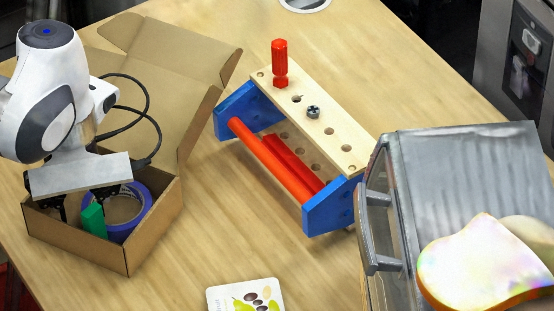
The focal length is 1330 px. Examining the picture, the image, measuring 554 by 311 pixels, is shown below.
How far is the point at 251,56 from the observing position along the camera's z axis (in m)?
2.163

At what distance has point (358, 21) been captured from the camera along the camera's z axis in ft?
7.257

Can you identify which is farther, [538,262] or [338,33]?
[338,33]

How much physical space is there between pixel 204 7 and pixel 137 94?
0.339 metres

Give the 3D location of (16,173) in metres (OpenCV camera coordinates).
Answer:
(-0.391, 0.026, 2.003)

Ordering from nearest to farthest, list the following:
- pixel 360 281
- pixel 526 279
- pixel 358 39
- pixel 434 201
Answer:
pixel 526 279
pixel 434 201
pixel 360 281
pixel 358 39

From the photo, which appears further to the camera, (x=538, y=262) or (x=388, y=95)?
(x=388, y=95)

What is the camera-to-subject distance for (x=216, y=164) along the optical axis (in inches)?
78.81

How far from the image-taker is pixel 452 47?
3411 mm

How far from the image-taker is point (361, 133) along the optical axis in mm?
1871

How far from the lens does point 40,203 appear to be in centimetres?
185.1

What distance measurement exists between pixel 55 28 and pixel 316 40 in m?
0.631

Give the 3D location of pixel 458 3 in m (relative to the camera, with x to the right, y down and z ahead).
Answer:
(0.480, -0.403, 3.530)

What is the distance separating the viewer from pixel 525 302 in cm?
148.0

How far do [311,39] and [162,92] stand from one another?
33.6 centimetres

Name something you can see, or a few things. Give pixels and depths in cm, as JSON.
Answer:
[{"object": "table grommet", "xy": [284, 5], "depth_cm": 224.4}, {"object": "red toy screwdriver", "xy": [278, 47], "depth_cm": 188.1}]

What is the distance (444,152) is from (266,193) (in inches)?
14.70

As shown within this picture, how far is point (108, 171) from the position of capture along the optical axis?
68.02 inches
